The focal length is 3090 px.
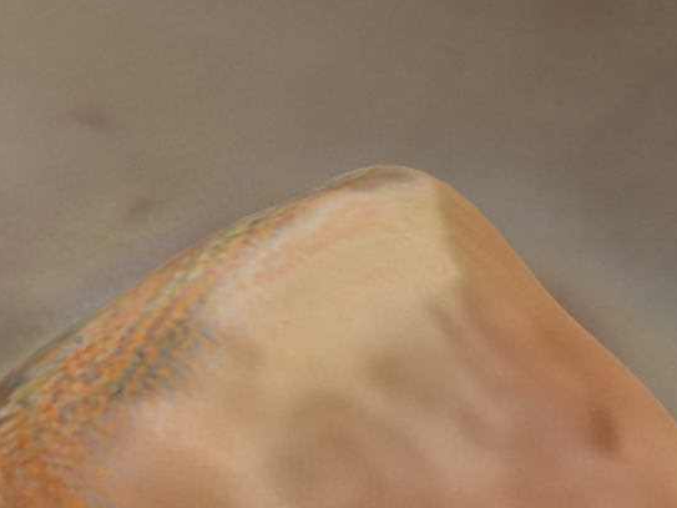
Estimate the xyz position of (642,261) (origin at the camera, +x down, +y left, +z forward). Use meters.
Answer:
(0.002, -0.070, 0.708)

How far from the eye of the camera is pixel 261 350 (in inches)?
21.81

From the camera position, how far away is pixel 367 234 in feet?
1.874

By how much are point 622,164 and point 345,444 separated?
0.182 metres

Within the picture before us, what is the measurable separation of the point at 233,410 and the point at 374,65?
18.0 centimetres

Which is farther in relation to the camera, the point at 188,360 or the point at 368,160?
the point at 368,160

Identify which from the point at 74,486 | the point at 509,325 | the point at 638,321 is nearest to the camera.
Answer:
the point at 74,486

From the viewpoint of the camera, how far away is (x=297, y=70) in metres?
0.707

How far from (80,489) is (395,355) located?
65 mm

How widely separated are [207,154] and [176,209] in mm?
16

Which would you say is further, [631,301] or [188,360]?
[631,301]

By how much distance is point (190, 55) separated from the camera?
0.702m

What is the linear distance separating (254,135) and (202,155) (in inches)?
0.54

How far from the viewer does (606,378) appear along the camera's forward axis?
1.925ft

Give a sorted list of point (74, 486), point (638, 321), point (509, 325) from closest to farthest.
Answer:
1. point (74, 486)
2. point (509, 325)
3. point (638, 321)

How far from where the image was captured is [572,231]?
70.7cm

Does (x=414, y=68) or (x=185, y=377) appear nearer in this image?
(x=185, y=377)

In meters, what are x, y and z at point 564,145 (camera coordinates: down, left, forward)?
(-0.025, -0.052, 0.716)

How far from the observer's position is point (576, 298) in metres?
0.699

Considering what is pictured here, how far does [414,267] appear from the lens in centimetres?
57.1

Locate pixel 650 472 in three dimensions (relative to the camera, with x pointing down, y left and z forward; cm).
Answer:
(4.1, -5.8, 58.0)

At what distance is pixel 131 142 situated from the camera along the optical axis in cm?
68.8

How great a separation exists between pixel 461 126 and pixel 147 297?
16.7 centimetres
